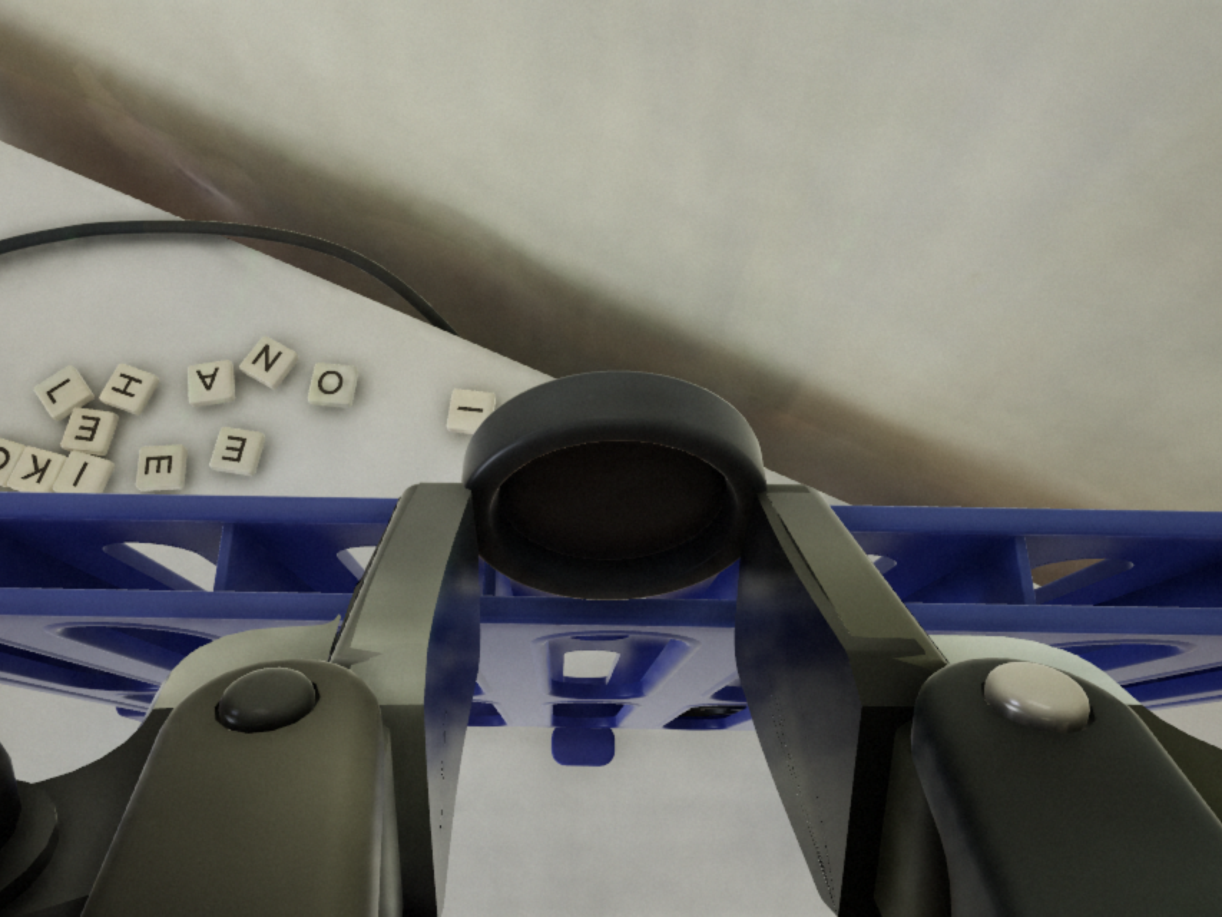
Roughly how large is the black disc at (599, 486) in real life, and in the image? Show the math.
Physical size ≈ 2.9 cm
Opposite edges: (473, 508), (761, 460)
Size in the image = √((761 − 473)² + (508 − 460)²) = 292 px
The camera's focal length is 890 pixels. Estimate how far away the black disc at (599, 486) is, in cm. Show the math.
Depth = focal length × physical size ÷ size in the image = 890 × 2.9 ÷ 292 = 8.8 cm
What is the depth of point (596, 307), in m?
0.45
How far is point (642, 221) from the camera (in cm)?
36.9
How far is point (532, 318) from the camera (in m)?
0.50
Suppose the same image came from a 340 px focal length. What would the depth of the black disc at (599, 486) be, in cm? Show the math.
Depth = focal length × physical size ÷ size in the image = 340 × 2.9 ÷ 292 = 3.4 cm
